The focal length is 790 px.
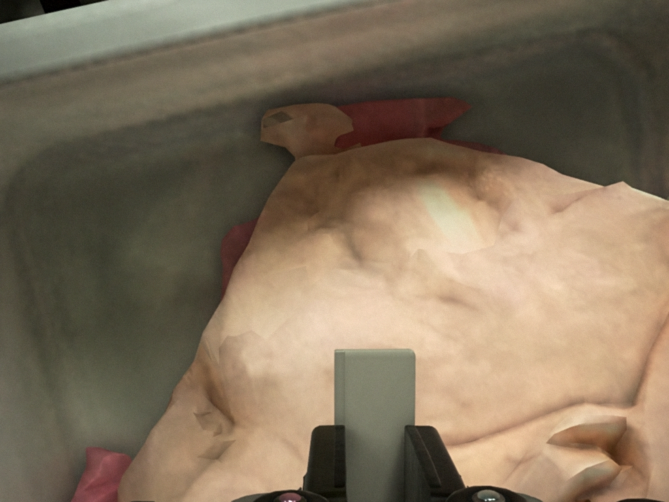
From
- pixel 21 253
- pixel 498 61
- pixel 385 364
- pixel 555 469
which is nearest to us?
pixel 385 364

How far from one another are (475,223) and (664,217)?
5.1 cm

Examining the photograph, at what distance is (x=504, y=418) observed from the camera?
207mm

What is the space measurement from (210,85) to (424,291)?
0.083 meters

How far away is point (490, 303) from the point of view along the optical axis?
0.210 meters

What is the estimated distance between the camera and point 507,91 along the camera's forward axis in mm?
280

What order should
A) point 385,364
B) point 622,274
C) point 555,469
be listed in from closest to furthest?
point 385,364
point 555,469
point 622,274

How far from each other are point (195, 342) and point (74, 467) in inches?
2.24

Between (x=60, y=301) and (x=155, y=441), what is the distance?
0.060 m

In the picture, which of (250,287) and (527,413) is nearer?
(527,413)

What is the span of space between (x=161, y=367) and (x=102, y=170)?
6.9 cm

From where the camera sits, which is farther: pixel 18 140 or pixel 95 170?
pixel 95 170

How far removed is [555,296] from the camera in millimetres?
211

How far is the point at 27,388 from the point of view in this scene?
0.786 ft

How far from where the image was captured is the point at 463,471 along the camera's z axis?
20.1 cm

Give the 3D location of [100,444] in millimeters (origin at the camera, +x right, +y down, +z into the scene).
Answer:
(-80, 66, 270)

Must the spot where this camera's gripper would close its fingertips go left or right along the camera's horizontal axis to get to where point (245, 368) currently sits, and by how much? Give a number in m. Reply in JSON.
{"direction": "left", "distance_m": 0.033}

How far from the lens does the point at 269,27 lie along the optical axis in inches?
6.89

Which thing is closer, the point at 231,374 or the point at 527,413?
the point at 527,413

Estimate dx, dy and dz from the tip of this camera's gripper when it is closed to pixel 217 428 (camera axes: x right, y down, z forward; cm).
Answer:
(-4.3, 1.0, 8.7)

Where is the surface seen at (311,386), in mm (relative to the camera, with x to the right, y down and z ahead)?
(-6, 37, 213)

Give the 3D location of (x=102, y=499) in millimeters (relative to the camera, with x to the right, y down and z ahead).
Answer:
(-72, 77, 245)

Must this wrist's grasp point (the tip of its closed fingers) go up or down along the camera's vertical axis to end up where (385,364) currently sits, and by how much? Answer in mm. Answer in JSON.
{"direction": "up", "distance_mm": 22}

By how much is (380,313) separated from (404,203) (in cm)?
3.4

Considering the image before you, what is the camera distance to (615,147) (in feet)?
0.944

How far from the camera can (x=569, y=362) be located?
8.10 inches

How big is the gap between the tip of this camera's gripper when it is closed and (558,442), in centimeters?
6.7
